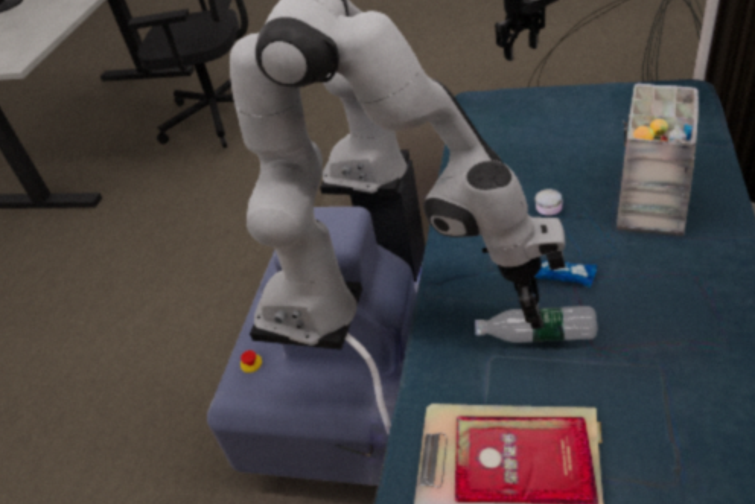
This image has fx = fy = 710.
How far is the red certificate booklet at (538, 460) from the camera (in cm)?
116.4
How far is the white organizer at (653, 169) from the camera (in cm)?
153.0
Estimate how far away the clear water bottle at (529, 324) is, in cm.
131.9
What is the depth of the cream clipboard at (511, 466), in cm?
116.1
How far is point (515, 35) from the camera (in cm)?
165.9
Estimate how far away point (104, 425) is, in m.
2.31
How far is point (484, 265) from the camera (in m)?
1.56
